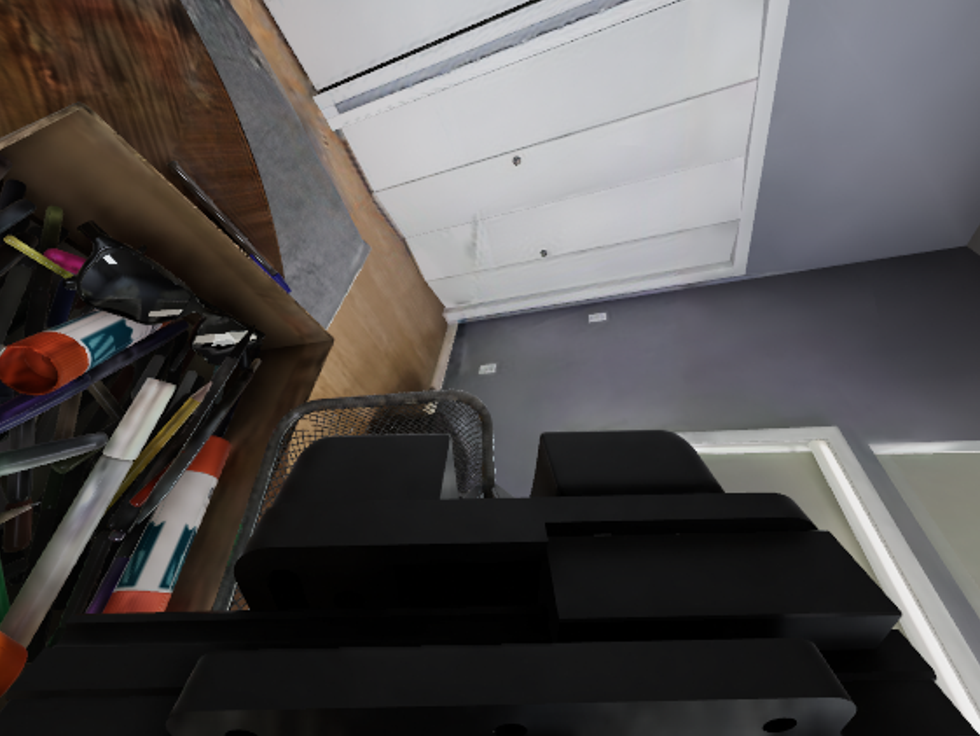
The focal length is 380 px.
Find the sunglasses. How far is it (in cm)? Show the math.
Location: (137, 299)
Edge pixels: (135, 321), (168, 271)
Apparent size = √((168 - 135)² + (321 - 271)²) = 60 px
Actual size ≈ 3.7 cm
Distance from the camera = focal length × actual size / apparent size = 380 × 3.7 / 60 = 23.4 cm
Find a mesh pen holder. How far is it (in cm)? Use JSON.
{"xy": [268, 460], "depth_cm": 16.3}
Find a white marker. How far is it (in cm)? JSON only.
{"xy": [25, 623], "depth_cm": 18.1}
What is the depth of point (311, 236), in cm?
117.1
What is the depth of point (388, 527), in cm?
3.9
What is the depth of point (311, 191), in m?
1.204
